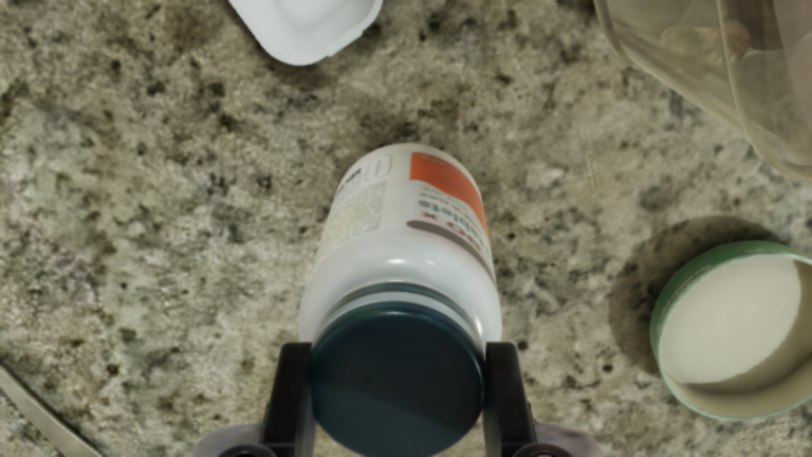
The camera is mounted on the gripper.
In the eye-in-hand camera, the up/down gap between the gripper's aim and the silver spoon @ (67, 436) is one hundred four millimetres down.
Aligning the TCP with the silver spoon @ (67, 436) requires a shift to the left.
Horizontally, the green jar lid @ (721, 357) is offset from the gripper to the right.
